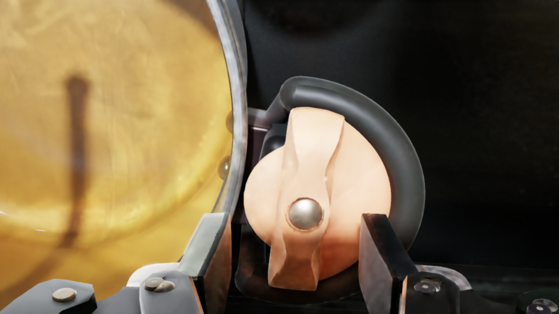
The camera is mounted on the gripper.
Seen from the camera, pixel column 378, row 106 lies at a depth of 7.7 inches.
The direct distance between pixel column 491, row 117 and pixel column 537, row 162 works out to 1.7 inches.
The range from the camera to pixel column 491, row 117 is 14.1 inches.
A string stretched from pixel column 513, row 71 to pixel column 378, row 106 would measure 7.5 inches.
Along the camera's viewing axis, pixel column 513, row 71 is 13.8 inches out.
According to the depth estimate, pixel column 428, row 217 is 14.9 inches from the camera.
